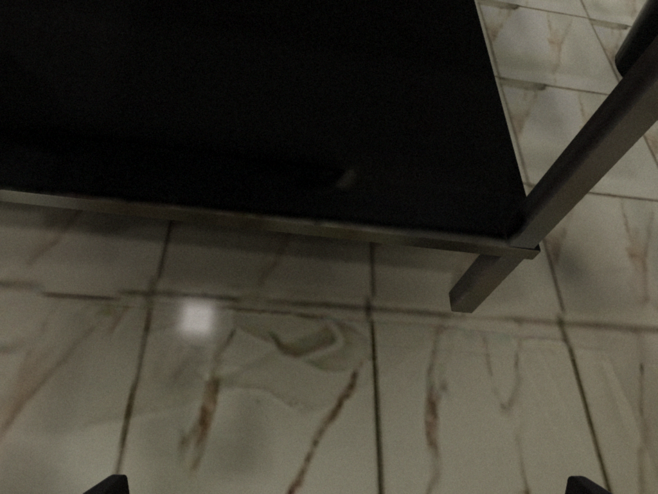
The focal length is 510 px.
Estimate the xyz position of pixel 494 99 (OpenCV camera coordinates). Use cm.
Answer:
(35.6, -31.7, 109.7)

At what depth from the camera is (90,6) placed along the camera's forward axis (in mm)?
1022

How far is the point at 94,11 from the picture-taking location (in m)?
1.016

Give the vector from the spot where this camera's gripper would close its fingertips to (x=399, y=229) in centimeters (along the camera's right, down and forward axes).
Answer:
(11.5, -8.1, 75.2)

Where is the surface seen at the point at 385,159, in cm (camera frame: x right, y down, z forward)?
(10.4, -16.2, 94.1)

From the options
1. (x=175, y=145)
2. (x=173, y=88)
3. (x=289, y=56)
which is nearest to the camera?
(x=175, y=145)

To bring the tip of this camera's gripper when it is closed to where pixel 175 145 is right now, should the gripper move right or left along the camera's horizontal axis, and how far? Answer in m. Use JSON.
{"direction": "left", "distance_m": 0.264}

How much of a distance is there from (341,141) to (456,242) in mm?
281

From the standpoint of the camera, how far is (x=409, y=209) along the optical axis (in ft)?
2.906

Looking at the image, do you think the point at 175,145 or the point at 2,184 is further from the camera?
the point at 175,145

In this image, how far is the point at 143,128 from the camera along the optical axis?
2.873ft

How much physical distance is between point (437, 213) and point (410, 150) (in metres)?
0.148

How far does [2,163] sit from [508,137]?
910 millimetres

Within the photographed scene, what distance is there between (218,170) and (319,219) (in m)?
0.191

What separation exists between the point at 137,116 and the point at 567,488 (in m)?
0.917

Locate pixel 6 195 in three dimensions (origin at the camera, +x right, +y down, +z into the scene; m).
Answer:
(-0.486, -0.078, 0.769)

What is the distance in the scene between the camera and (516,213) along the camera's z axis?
0.868m

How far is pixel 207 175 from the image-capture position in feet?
2.776

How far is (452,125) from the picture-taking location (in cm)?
102.7

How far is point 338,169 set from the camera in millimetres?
906

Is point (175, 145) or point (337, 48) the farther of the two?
point (337, 48)

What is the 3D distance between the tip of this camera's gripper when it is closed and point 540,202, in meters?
0.775

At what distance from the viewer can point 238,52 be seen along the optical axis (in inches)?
40.49

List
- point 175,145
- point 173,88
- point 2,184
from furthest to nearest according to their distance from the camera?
point 173,88, point 175,145, point 2,184

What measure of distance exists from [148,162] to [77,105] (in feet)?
0.574
